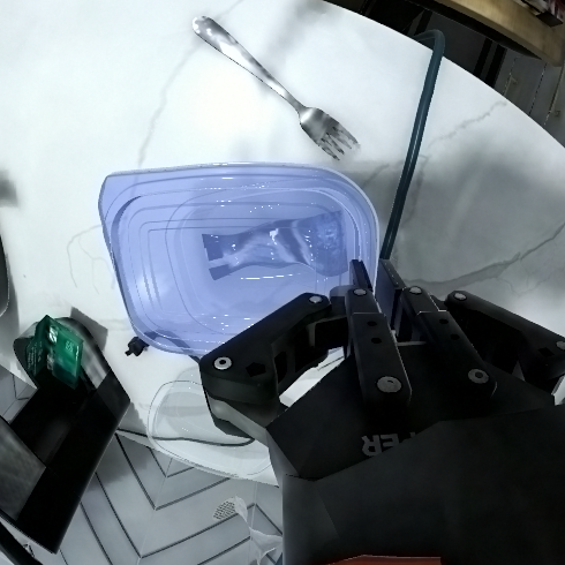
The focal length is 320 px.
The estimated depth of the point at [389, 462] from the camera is 4.1 cm.
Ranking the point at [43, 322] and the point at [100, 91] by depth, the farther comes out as the point at [43, 322].
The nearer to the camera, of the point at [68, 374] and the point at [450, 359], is the point at [450, 359].
